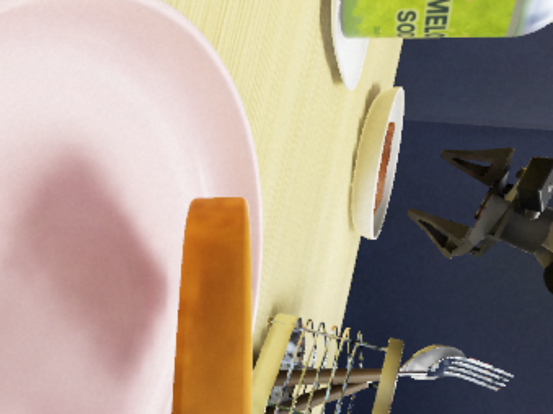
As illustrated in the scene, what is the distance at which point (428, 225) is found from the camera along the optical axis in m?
0.64

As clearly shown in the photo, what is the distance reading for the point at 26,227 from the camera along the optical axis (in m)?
0.12

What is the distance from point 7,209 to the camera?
4.62 inches

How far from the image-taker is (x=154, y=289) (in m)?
0.19

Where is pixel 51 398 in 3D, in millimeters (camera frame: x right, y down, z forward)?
(-72, 61, 139)

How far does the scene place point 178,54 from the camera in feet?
0.50

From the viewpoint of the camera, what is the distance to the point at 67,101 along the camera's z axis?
0.14 metres

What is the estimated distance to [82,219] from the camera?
14.6 centimetres

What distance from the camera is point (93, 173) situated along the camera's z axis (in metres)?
0.15

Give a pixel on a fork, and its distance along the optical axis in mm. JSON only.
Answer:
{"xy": [434, 370], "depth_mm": 394}

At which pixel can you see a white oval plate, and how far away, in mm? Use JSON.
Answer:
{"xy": [364, 199], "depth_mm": 615}

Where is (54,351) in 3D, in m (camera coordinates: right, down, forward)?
(-0.070, 0.045, 0.139)
